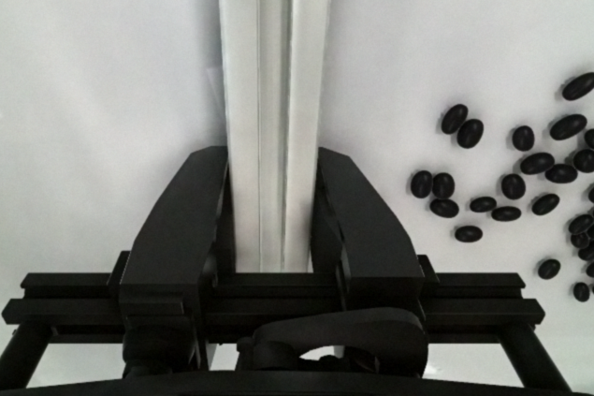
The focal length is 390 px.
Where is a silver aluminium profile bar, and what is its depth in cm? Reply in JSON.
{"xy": [267, 186], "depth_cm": 9.8}
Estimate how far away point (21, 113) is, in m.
0.108
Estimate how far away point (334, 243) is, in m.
0.078
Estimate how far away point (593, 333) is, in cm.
16.2
